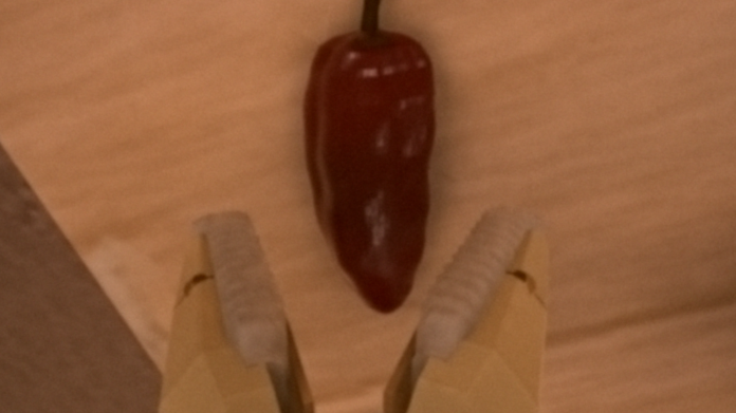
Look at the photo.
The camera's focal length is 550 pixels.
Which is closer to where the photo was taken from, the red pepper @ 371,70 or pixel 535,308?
I'd say pixel 535,308.
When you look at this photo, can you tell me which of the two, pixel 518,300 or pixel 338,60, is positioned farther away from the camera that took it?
Pixel 338,60 lies farther out.
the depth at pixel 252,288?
It's roughly 114 millimetres from the lens.
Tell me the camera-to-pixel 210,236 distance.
Approximately 150 millimetres.
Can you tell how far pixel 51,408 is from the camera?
Approximately 957 millimetres.
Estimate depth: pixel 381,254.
The camera is 232 millimetres from pixel 381,254.
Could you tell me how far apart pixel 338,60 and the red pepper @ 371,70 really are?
Just about 12 millimetres.
